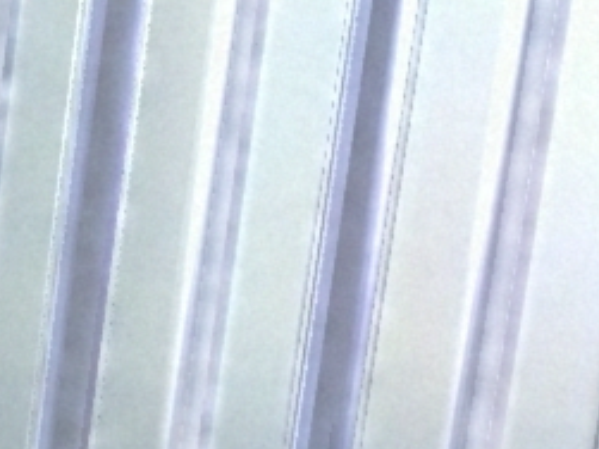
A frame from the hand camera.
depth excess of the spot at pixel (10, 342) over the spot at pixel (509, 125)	4.5 cm
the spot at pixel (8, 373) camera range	22.9 cm
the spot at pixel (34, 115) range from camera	22.5 cm
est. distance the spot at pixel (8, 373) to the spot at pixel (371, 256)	5.3 cm
